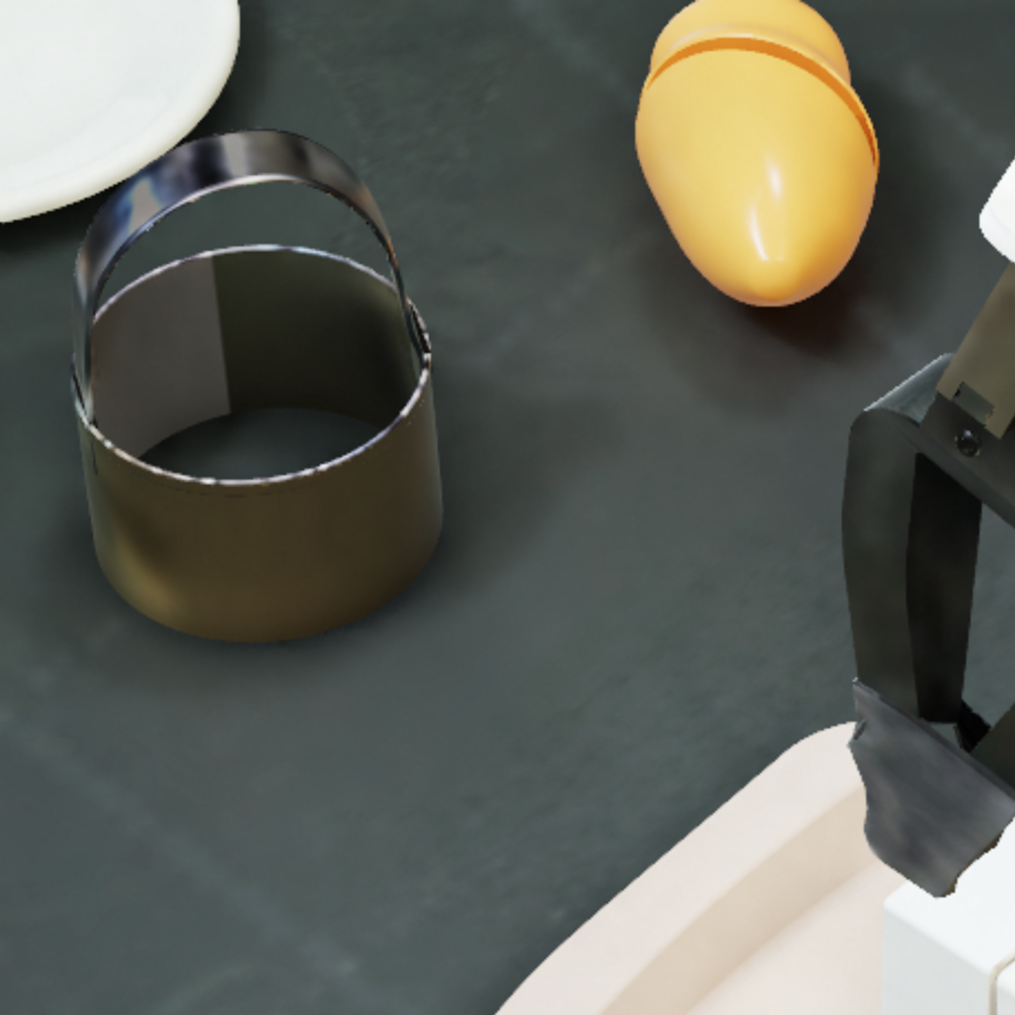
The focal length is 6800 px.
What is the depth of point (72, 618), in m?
1.057
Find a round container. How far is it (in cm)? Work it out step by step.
Position in the image: (360, 347)
Edges: (215, 133), (291, 639)
Apparent size = sqrt((291 - 215)**2 + (639 - 133)**2) = 512 px
Physical size ~ 8.1 cm
Distance = focal length * physical size / apparent size = 6800 * 8.1 / 512 = 107.6 cm
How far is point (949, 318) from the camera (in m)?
1.110
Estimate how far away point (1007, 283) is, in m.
0.801
